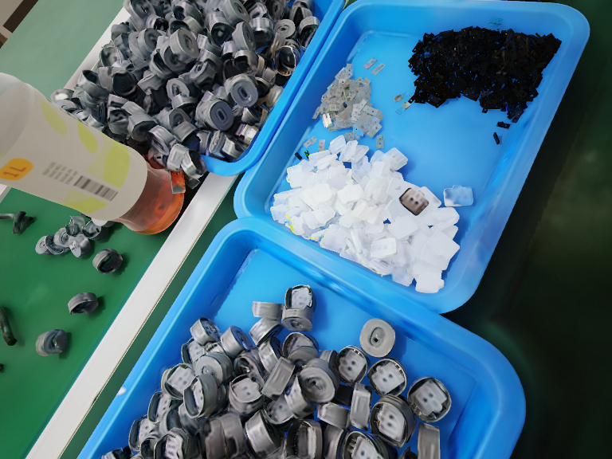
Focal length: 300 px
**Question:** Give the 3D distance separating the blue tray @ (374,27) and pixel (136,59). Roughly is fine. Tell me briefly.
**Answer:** Looks like 0.28 m.

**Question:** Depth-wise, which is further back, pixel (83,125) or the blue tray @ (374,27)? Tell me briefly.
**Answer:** The blue tray @ (374,27), I'd say.

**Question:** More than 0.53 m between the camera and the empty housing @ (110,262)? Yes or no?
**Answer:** no

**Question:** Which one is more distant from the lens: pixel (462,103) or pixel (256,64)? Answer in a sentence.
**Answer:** Pixel (256,64) is further away.

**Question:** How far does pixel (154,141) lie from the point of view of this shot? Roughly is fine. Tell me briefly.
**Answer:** Somewhere near 0.30 m.

